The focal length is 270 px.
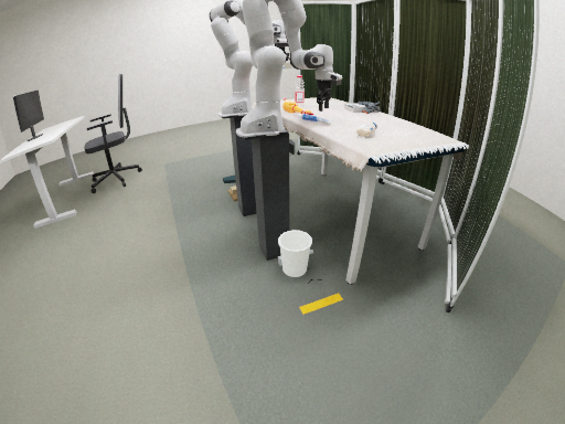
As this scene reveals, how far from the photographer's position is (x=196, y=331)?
1.11m

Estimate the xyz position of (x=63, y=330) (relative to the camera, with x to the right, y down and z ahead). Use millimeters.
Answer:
(-1166, 631, 1003)

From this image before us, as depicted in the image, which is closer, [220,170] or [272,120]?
[272,120]

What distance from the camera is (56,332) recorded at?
981mm

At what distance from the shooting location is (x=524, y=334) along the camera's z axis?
910 millimetres

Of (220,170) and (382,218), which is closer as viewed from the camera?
(382,218)

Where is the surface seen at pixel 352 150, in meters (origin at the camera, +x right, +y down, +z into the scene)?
(0.270, -0.236, 0.997)

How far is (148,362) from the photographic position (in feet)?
3.11

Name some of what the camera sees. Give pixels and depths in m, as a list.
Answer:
- orange rubber chicken (291, 107): 1.520 m
- clear plastic bottle (298, 88): 1.642 m

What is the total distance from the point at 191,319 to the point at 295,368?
0.54 m

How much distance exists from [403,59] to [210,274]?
2.05 meters

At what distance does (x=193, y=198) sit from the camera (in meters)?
2.17

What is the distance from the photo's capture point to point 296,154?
9.828ft

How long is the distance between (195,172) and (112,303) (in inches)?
65.73

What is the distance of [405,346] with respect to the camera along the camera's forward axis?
3.314 ft

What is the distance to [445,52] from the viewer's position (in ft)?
4.74

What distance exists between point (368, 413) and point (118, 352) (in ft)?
3.59
